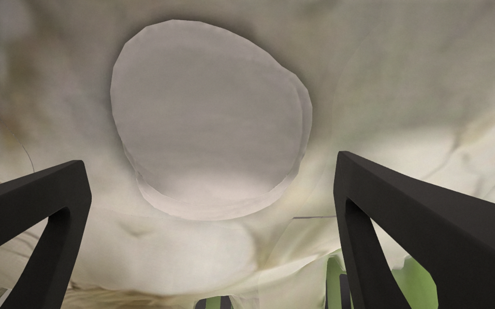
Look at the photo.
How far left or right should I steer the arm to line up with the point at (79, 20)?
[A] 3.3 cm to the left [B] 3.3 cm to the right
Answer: A
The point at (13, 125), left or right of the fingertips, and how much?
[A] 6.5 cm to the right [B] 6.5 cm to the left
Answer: B
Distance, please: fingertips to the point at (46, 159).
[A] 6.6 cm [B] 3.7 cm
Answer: A
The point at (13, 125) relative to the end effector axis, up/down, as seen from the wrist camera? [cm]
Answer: 0.6 cm up
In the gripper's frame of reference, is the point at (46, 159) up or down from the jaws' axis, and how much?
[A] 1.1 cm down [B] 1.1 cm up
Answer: A
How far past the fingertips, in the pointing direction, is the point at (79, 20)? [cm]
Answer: 0.9 cm
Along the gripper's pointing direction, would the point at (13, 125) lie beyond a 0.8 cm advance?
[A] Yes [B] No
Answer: A
